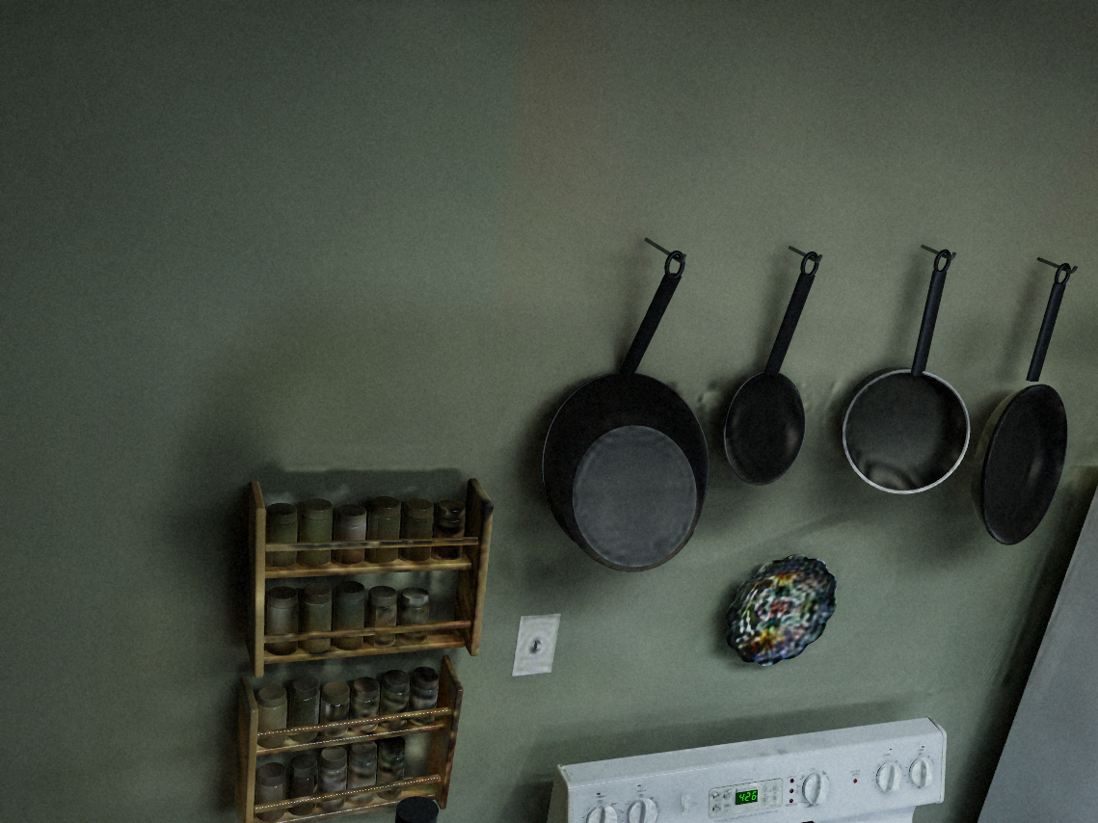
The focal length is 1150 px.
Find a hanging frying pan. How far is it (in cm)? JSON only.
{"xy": [1018, 478], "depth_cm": 201.8}
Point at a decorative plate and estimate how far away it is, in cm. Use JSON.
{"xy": [777, 623], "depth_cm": 202.5}
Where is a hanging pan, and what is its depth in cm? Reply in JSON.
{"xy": [899, 427], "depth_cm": 189.6}
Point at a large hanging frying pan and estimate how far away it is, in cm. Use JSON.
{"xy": [641, 453], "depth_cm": 166.3}
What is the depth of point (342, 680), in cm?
173.7
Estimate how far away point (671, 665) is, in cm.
198.6
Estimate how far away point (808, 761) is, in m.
2.019
